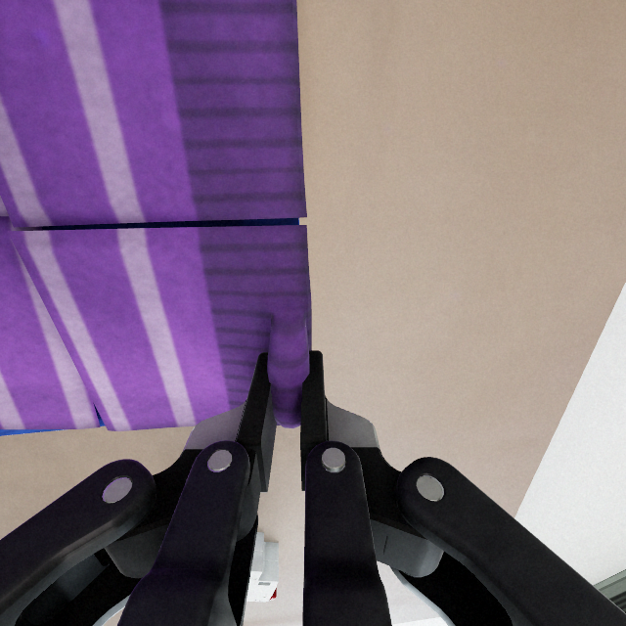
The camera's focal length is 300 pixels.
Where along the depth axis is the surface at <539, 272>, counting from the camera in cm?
~22.9cm.
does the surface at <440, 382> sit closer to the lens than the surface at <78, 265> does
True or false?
False.
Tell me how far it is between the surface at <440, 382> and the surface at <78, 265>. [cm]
~26.8cm.
